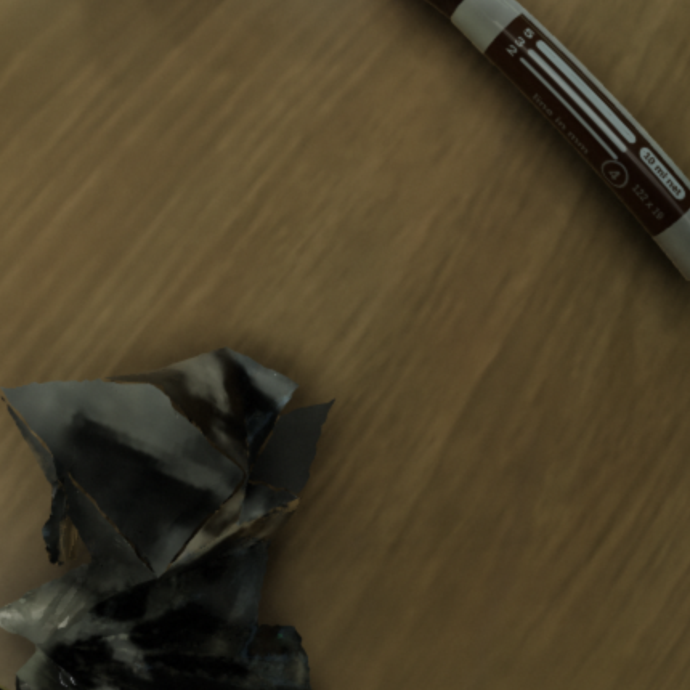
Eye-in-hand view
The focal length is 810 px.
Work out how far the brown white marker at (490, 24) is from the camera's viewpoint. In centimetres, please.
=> 19.4 cm.
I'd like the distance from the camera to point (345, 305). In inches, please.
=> 7.6 in.
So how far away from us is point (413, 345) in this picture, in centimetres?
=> 19.4 cm.
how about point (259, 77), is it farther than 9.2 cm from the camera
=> Yes.
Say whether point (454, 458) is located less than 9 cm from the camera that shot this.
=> No.
